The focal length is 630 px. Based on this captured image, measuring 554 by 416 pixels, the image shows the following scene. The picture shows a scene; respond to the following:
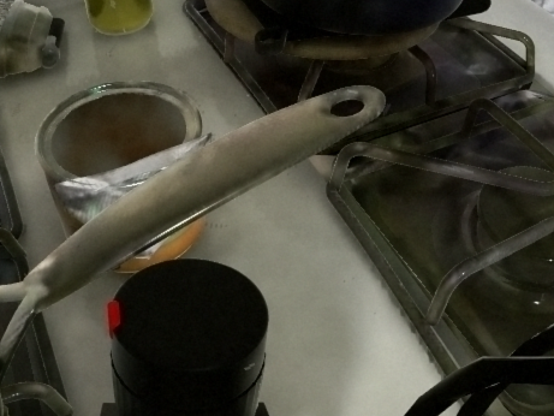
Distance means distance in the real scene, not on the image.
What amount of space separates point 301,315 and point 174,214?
0.124m

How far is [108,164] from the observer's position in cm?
36.6

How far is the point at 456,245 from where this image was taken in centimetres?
36.5

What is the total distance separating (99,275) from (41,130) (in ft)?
0.424

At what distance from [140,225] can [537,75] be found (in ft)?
1.230

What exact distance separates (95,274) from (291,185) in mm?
187

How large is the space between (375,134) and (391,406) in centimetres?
19.2

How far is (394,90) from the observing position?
47.2cm

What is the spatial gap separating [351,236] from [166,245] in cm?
10.2

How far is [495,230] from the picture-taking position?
13.28 inches

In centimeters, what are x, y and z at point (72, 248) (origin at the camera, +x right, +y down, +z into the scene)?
(-7.1, 1.4, 21.1)

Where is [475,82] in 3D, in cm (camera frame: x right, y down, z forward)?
(16.0, -9.7, 48.3)

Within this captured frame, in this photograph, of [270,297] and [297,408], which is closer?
[297,408]

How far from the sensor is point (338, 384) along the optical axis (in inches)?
11.28

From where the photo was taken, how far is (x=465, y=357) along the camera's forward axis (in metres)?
0.297

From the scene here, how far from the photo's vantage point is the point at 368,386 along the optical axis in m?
0.286

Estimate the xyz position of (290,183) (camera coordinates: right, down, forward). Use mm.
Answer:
(8, -15, 377)

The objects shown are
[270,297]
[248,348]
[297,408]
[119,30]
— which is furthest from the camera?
[119,30]

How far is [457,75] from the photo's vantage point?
1.607 ft

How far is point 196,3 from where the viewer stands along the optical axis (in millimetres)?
522

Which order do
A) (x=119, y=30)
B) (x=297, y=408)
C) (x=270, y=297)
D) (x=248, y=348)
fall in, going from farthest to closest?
(x=119, y=30) > (x=270, y=297) > (x=297, y=408) > (x=248, y=348)

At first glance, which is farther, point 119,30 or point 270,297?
point 119,30
